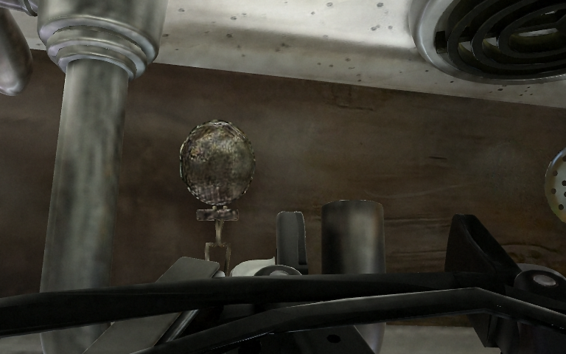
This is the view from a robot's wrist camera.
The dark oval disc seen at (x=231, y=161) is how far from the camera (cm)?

26.9 centimetres

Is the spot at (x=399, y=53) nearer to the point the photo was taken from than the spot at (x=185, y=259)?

Nope

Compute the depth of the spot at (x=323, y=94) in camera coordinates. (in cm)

34.7 centimetres

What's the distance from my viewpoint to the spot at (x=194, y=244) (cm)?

30.5 centimetres

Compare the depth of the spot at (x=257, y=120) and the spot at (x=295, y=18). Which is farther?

The spot at (x=257, y=120)

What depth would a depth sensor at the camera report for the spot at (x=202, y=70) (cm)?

33.6 centimetres

